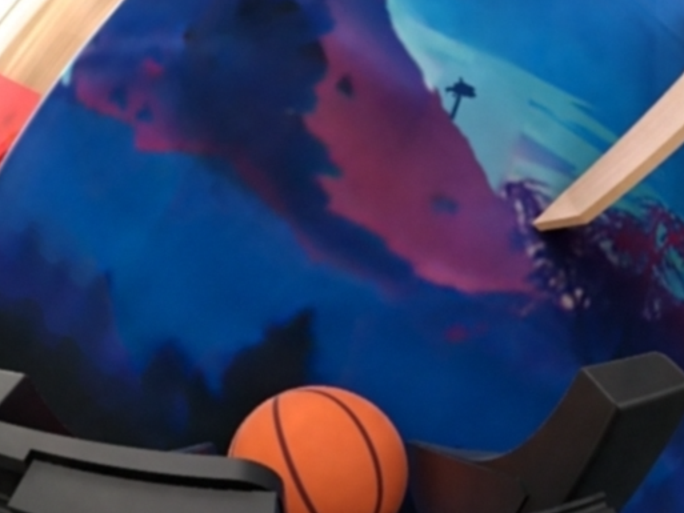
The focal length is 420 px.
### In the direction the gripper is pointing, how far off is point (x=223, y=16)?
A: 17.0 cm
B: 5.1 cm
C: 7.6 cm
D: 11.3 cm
D

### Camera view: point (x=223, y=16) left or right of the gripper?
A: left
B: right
A

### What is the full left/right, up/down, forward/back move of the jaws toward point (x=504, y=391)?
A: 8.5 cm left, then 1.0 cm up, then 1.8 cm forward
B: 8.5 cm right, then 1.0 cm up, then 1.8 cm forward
B

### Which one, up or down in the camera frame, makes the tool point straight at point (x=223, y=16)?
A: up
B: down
A

